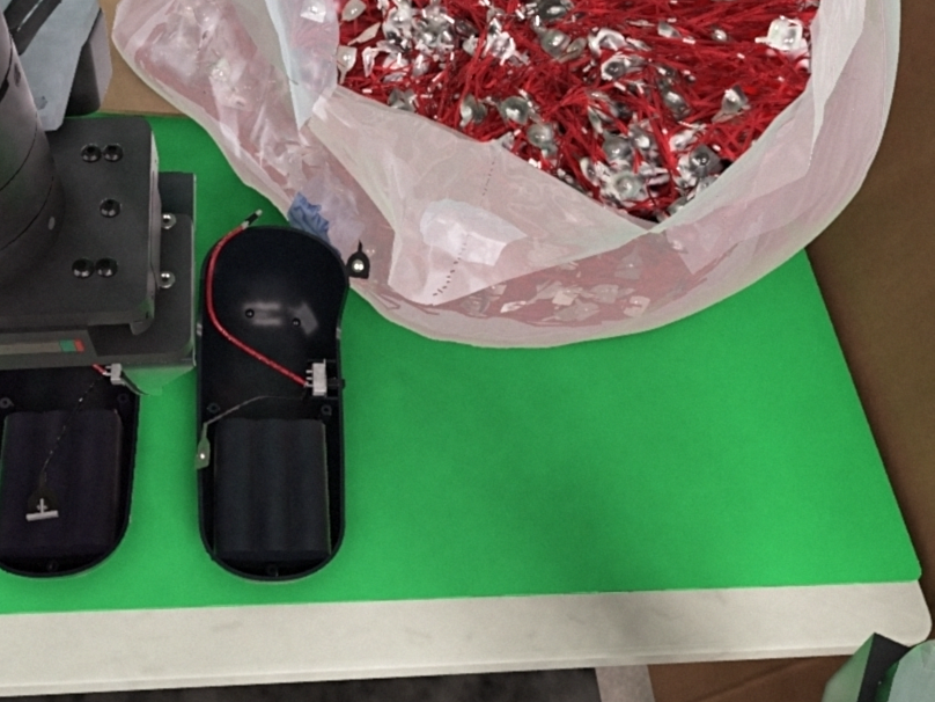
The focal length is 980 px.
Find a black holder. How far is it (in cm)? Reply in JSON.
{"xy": [259, 283], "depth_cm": 42.4}
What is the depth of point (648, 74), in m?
0.421
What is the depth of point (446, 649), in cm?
37.7
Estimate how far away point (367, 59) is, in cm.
41.2
